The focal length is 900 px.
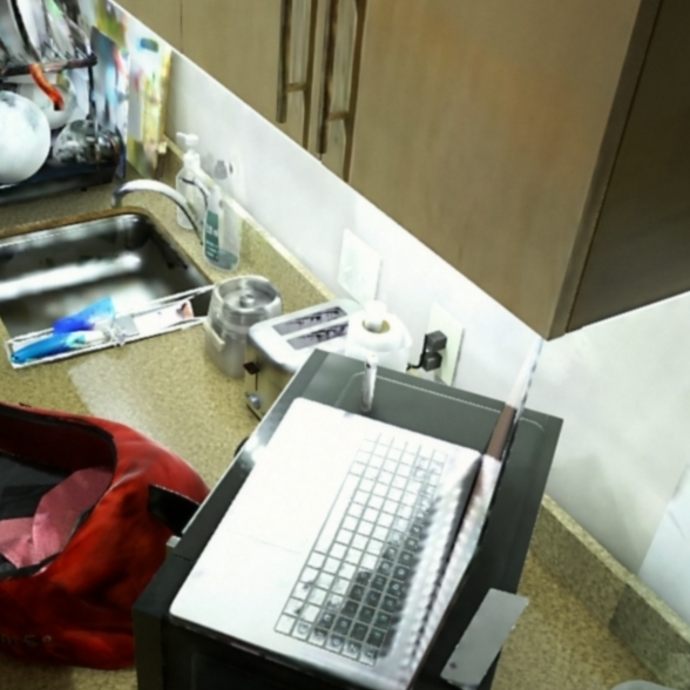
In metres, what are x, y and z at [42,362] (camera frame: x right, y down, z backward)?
(-0.563, 0.032, -1.653)

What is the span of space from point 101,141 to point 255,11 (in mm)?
1234

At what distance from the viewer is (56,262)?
7.085 feet

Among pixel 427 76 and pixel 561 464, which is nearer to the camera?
pixel 427 76

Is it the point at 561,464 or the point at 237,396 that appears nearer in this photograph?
the point at 561,464

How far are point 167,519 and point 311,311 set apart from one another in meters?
0.54

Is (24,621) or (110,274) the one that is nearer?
(24,621)

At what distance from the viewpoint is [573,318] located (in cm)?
79.6

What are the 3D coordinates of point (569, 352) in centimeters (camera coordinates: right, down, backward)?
(30.7, 1.1, -124.2)

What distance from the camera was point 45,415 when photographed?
51.48 inches

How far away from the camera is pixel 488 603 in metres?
0.93

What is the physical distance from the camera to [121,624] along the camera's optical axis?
45.45 inches

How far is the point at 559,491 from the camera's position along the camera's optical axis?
4.379ft

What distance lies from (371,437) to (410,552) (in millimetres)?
183

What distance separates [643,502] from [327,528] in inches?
18.47

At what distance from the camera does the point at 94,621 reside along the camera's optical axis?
1134 mm

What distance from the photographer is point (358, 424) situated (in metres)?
1.12
